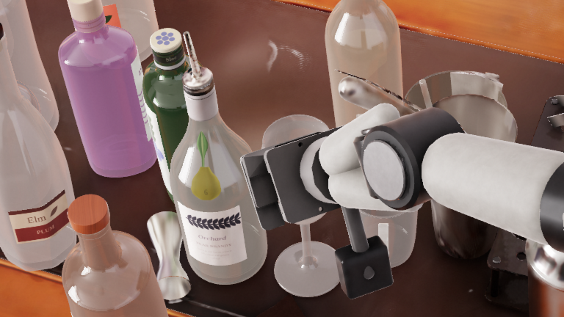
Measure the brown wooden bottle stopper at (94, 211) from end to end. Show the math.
Actual size ≈ 3.5 cm
Edge pixels: (69, 220), (108, 207)
Size in the image = √((108 - 69)² + (220 - 207)²) = 41 px
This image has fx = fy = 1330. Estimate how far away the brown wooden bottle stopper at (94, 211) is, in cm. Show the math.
Distance from the camera = focal length × actual size / size in the image = 1330 × 3.5 / 41 = 113.5 cm
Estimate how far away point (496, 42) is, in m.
1.555
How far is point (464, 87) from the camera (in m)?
1.409
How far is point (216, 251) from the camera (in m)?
1.319
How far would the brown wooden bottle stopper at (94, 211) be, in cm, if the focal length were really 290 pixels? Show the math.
Distance from the camera = focal length × actual size / size in the image = 290 × 3.5 / 41 = 24.8 cm
